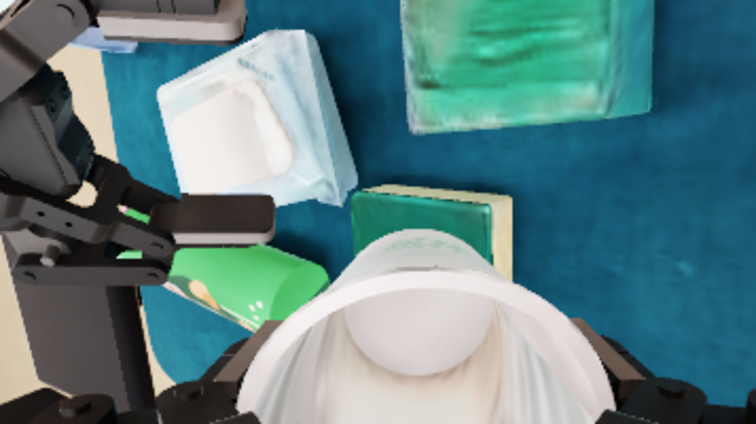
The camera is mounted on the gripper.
Prompt: Forward gap along the gripper's axis between gripper tips and the light blue wipes pack at x=221, y=126 in meters?
Response: 0.29

Prompt: Checking alignment with the light blue wipes pack at x=221, y=126: does the arm go left or right?
Response: left

Prompt: Am I supposed to move up or down in my camera frame to point at the light blue wipes pack at x=221, y=126?
Response: up

